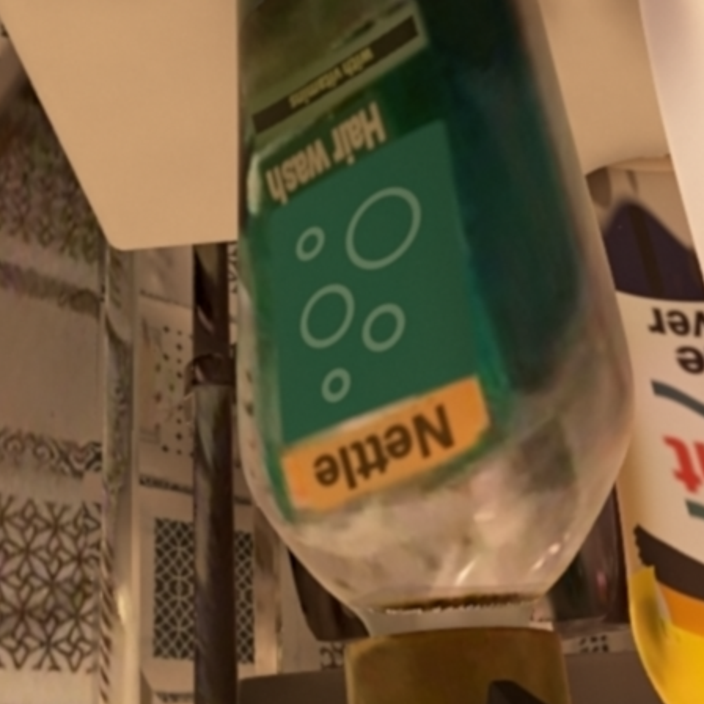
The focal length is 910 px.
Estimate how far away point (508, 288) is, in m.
0.165
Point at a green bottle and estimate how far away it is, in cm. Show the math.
Position in the image: (366, 134)
Opposite edges: (237, 223), (590, 198)
Size in the image = √((590 − 237)² + (223 − 198)²) = 354 px
Physical size ≈ 7.9 cm
Depth = focal length × physical size ÷ size in the image = 910 × 7.9 ÷ 354 = 20.3 cm
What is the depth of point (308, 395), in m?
0.184
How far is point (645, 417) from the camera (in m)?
0.325
